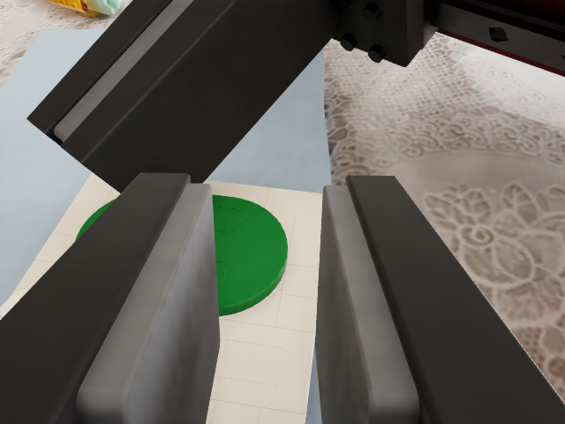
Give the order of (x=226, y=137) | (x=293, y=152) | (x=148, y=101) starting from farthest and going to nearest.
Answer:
(x=293, y=152) > (x=226, y=137) > (x=148, y=101)

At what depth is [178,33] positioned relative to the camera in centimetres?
8.2

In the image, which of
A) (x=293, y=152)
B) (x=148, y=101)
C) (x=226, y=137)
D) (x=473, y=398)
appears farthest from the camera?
(x=293, y=152)

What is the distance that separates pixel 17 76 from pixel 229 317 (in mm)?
151

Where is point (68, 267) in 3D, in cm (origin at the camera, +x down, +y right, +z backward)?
(0.5, -1.8, -3.9)

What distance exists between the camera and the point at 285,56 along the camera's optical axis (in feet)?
0.328

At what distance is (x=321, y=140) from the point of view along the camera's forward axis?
0.517ft

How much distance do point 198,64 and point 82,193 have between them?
5.5cm

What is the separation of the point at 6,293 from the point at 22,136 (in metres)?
0.069

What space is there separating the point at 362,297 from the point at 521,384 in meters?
0.013

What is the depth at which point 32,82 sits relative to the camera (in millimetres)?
181

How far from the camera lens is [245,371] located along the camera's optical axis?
0.086 m

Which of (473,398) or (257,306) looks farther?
(257,306)

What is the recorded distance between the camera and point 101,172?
8.0cm

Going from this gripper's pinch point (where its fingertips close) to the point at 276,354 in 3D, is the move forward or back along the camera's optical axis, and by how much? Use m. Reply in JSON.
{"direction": "forward", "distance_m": 0.023}

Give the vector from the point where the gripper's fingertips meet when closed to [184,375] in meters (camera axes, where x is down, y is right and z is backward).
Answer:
(0.008, -0.007, 0.021)

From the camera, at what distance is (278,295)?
0.098 metres

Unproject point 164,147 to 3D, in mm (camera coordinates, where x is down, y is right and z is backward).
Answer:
(-12, -22, -88)

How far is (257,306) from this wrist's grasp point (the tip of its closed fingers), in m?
0.032

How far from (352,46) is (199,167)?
0.153ft

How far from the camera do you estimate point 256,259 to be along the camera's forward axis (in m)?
0.100

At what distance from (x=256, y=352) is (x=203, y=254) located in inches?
1.63

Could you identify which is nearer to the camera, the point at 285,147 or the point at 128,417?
the point at 128,417

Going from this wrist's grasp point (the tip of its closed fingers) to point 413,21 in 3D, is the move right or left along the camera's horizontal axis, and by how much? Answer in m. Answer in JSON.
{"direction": "right", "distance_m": 0.029}

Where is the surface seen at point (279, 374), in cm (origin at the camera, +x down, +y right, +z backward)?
(3.0, -0.1, -8.6)

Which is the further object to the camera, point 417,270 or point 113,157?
point 113,157

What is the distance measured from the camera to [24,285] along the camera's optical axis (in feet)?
0.323
